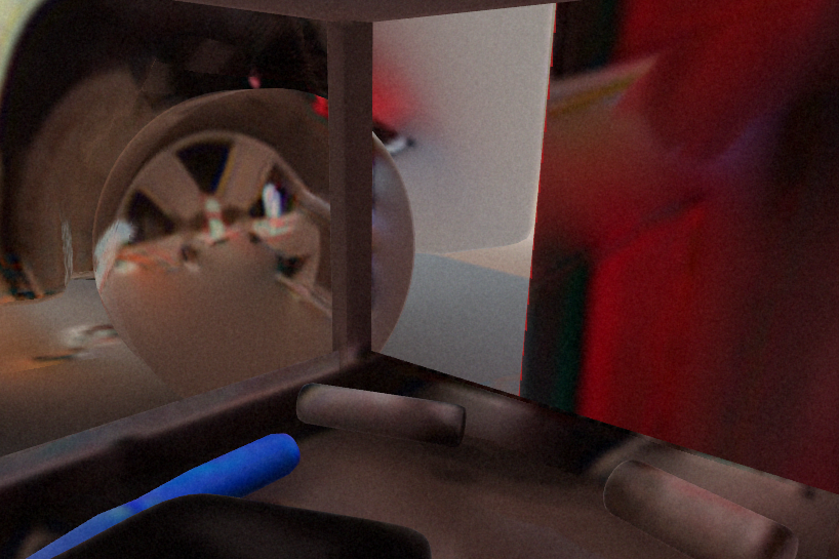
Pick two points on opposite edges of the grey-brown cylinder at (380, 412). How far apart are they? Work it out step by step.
Actual size ≈ 13.4 cm
Opposite edges: (297, 399), (464, 427)
Apparent size = sqrt((464 - 297)^2 + (427 - 399)^2) = 169 px
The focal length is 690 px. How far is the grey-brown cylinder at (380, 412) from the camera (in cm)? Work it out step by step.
Distance = focal length * actual size / apparent size = 690 * 13.4 / 169 = 54.7 cm
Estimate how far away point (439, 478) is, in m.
0.481
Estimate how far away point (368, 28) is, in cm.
51.2
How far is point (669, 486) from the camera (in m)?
0.397
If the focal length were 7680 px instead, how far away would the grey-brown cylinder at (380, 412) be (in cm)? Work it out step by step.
Distance = focal length * actual size / apparent size = 7680 * 13.4 / 169 = 608.9 cm
